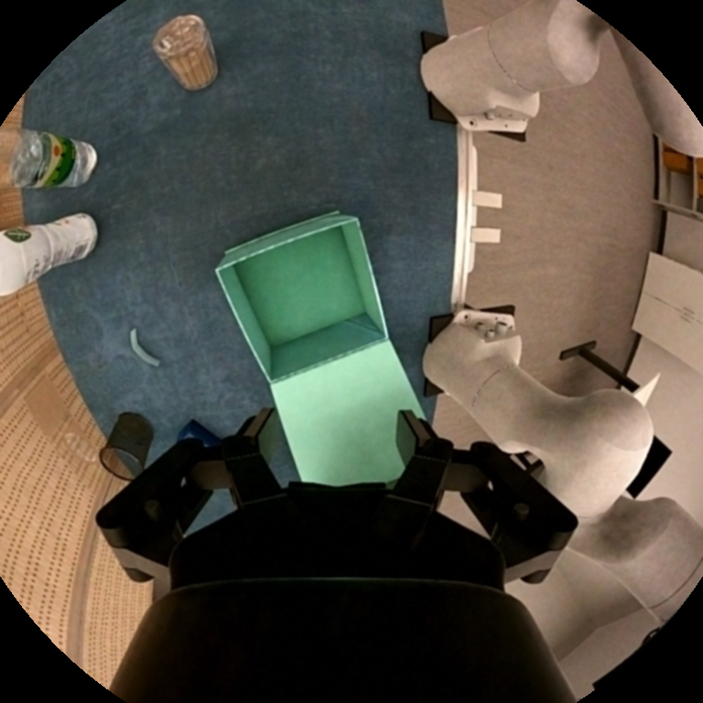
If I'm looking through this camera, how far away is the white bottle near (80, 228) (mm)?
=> approximately 226 mm
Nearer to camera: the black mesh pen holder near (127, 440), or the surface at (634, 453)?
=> the surface at (634, 453)
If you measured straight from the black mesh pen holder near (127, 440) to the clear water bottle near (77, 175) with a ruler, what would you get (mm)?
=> approximately 405 mm
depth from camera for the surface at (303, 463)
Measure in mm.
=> approximately 318 mm
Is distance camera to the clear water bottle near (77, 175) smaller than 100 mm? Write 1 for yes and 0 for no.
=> 0
